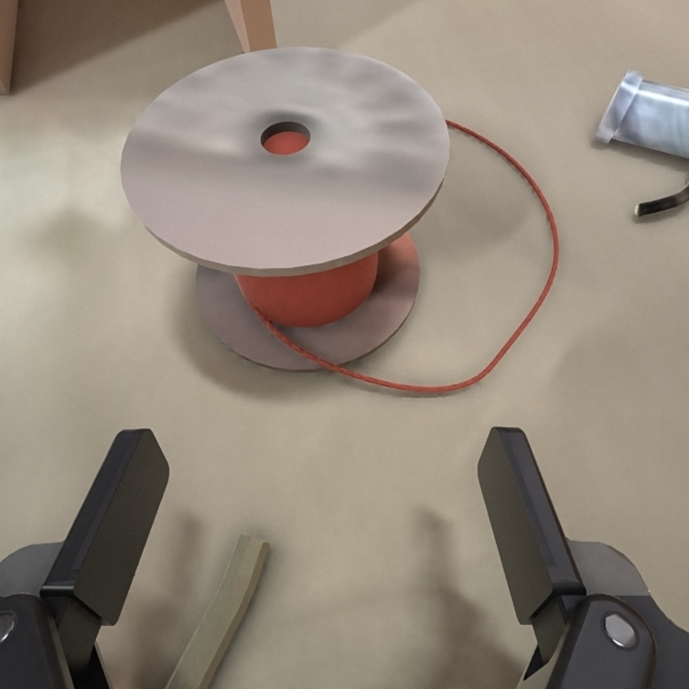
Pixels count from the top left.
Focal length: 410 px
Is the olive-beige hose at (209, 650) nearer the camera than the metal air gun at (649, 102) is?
yep
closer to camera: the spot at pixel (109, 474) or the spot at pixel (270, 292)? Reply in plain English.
That would be the spot at pixel (109, 474).
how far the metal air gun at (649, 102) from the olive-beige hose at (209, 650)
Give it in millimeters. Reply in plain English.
roughly 333 mm
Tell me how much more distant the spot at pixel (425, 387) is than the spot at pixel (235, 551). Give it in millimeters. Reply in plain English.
Roughly 33 mm.
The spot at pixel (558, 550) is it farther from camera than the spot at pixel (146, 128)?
nope
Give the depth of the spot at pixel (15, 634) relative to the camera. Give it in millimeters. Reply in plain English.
Estimated at 65 mm.
